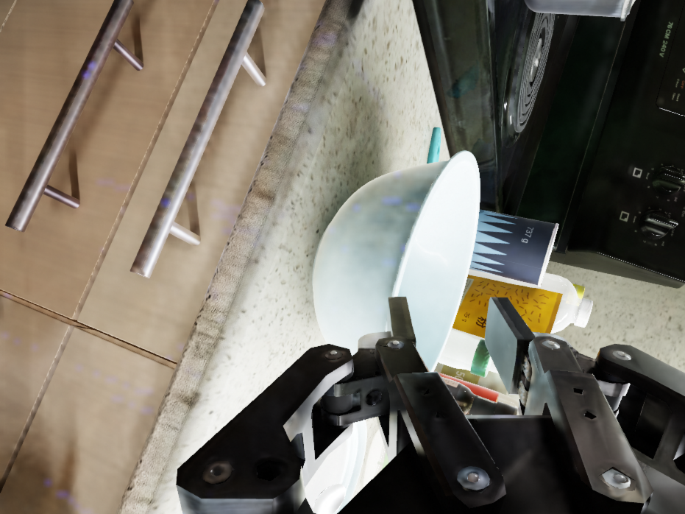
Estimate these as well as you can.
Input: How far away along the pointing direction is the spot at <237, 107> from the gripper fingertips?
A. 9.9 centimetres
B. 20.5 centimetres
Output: B
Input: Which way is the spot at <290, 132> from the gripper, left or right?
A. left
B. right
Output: A
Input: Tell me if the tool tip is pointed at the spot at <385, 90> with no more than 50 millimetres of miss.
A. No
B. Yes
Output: A
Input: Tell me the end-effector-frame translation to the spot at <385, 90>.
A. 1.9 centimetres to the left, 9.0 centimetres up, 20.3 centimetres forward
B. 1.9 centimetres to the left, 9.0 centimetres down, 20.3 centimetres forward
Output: A
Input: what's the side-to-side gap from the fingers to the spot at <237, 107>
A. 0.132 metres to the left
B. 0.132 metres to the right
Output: A
